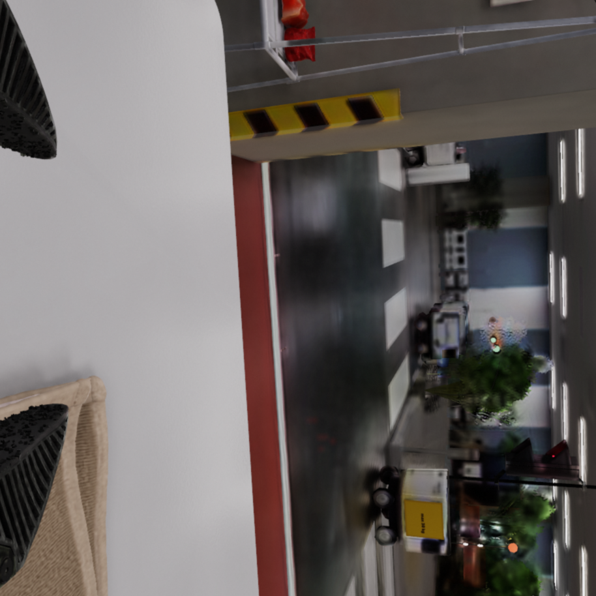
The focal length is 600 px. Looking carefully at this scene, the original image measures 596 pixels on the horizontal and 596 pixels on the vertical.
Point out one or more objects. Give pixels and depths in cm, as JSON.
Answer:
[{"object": "rack", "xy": [268, 14], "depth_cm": 175.4}]

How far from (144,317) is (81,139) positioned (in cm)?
13.9

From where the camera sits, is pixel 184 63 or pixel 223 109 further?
pixel 223 109

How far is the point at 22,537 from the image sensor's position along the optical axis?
14.5 centimetres

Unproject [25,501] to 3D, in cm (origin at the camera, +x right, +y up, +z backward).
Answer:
(-6.7, -5.0, -14.7)

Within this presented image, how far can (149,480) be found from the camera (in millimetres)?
464

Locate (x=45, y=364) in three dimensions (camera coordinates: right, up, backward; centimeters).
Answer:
(-15.1, -4.0, -36.0)

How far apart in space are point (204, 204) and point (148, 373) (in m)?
0.18

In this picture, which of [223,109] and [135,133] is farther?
[223,109]

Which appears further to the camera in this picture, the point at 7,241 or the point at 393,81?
the point at 393,81

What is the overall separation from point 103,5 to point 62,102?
9.3 cm

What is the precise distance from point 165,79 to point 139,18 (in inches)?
1.99

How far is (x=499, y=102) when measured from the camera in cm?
192.4

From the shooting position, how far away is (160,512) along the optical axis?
479 millimetres

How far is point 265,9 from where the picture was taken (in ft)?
5.60

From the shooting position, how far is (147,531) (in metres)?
0.46

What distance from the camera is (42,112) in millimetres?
165

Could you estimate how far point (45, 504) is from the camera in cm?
16.1
